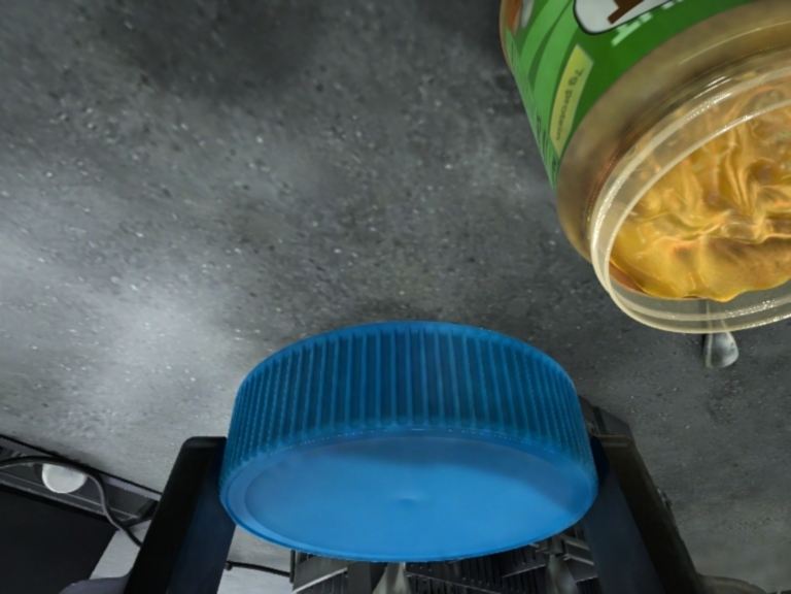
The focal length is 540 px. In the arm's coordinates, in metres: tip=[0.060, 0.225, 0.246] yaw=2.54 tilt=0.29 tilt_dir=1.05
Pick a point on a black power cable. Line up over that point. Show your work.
Black power cable: at (83, 468)
Where the gripper would land: (393, 84)
Gap right in the picture ≈ -0.255 m
Gap up in the picture ≈ -0.326 m
Picture right, in the arm's axes = (cos(yaw), sin(yaw)) = (cos(2.54), sin(2.54)) = (-0.824, 0.566)
Picture up, in the arm's axes = (-sin(yaw), cos(yaw)) = (-0.566, -0.824)
Move = gap right · picture right + gap up · picture up = -0.255 · (-0.824, 0.566) + (-0.326) · (-0.566, -0.824) = (0.395, 0.124) m
New position = tip + move = (0.060, 0.225) + (0.395, 0.124) = (0.455, 0.349) m
Length of the move = √(0.395² + 0.124²) = 0.414 m
Lined up before moving (within 0.02 m)? 0.414 ≥ 0.02, so no
